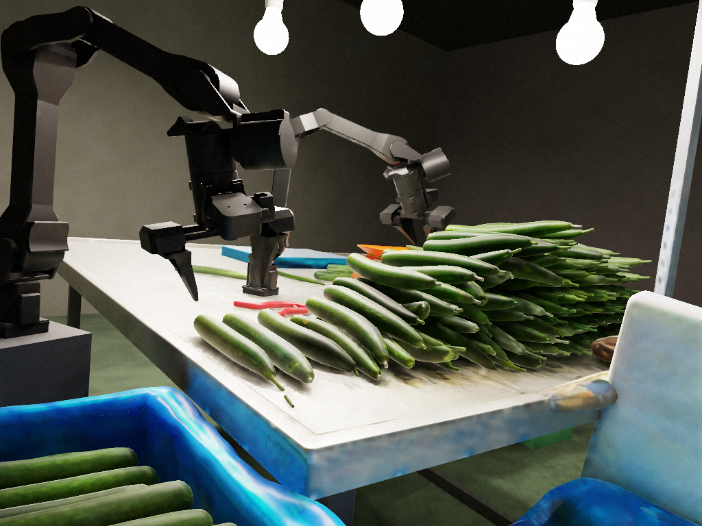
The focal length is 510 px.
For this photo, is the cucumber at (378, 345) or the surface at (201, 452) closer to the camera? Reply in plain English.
The surface at (201, 452) is closer to the camera.

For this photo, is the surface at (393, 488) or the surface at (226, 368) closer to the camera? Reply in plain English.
The surface at (226, 368) is closer to the camera.

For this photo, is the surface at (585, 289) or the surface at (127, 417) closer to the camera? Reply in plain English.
The surface at (127, 417) is closer to the camera.

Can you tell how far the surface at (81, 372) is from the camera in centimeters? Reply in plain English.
Somewhere near 73.9 cm.

